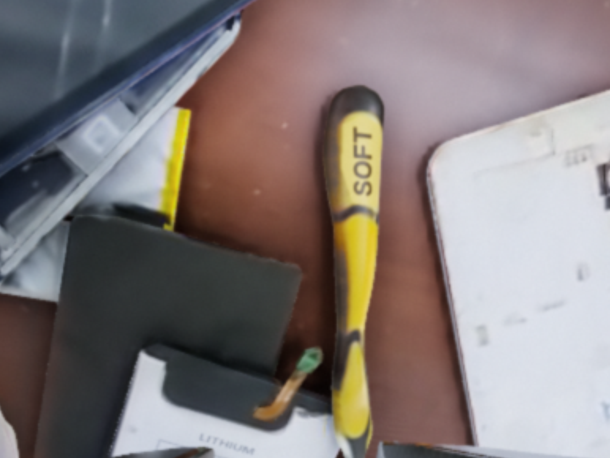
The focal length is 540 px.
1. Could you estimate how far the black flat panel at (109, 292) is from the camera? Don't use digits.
Sixteen centimetres.
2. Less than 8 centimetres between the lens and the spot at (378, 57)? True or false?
False.
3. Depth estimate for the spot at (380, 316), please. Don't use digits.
Eighteen centimetres.
